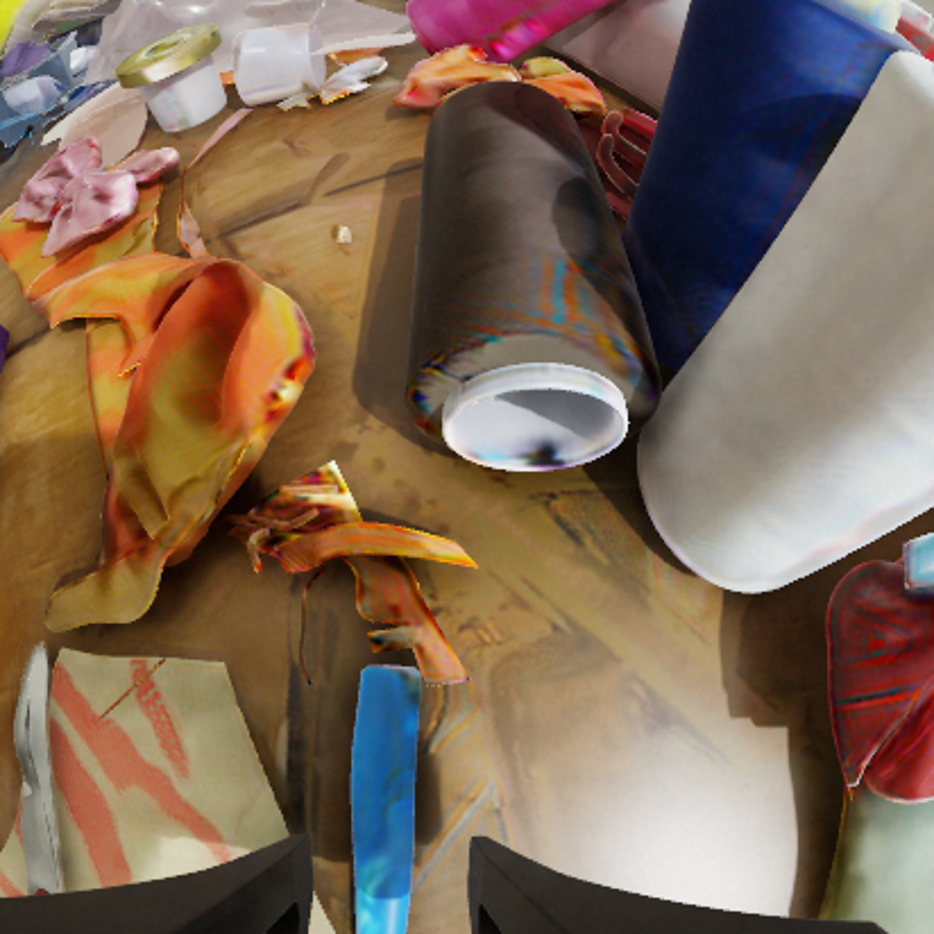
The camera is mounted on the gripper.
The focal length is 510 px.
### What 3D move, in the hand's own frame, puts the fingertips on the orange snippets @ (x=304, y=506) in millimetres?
Left: 22 millimeters, up: 70 millimeters, forward: 41 millimeters.

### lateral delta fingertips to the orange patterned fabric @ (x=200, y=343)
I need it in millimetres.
Left: 51 millimeters.

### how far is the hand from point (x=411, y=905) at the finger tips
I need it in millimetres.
Approximately 31 millimeters.

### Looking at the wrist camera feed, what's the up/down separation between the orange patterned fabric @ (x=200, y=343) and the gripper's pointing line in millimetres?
Up: 113 millimeters.

